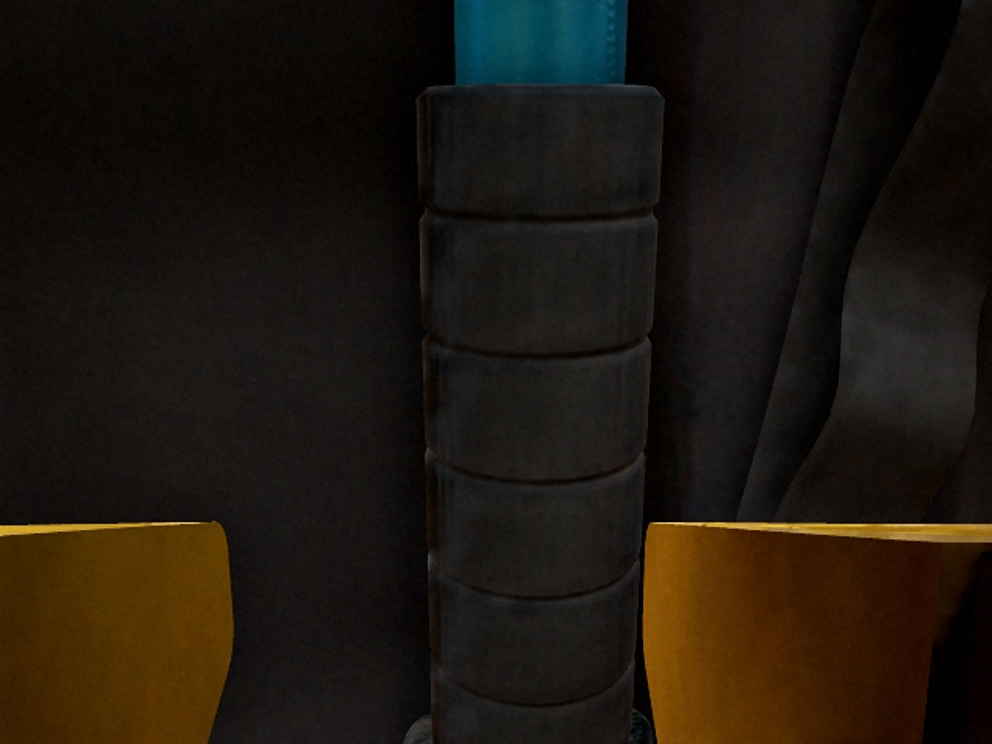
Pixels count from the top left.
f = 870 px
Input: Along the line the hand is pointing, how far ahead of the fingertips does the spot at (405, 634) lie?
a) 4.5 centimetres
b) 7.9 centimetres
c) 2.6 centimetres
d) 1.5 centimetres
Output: c
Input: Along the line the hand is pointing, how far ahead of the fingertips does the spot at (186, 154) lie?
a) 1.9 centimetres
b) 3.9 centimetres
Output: a
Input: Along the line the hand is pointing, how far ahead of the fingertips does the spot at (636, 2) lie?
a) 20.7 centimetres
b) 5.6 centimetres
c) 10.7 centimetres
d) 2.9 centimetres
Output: d
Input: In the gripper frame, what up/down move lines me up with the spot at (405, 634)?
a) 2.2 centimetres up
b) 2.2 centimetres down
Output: b
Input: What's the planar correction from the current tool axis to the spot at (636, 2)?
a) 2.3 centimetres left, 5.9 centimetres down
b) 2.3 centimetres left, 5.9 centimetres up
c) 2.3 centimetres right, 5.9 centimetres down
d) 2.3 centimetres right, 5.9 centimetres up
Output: d
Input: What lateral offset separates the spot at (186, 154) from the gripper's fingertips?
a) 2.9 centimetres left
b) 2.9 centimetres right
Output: a
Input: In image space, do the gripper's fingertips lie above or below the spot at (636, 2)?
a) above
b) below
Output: b
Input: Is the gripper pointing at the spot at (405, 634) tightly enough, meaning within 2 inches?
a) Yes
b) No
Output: a
